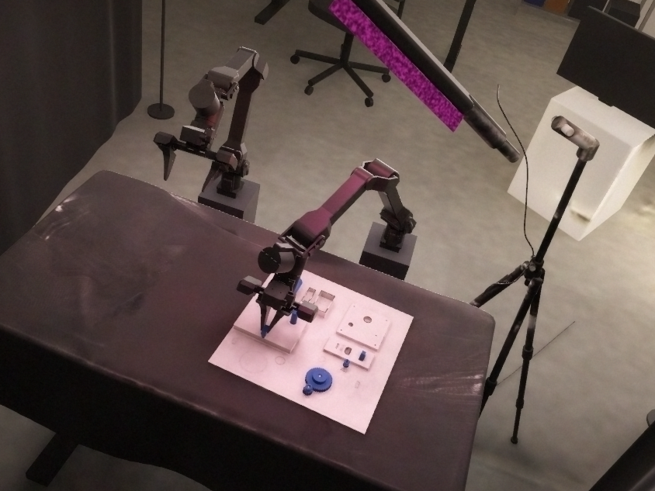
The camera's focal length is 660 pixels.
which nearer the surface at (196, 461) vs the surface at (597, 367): The surface at (196, 461)
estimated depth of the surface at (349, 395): 1.50 m
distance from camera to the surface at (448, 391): 1.56 m
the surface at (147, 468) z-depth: 2.07 m
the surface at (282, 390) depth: 1.47 m
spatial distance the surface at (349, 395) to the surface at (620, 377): 1.71 m
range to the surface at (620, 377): 2.72 m
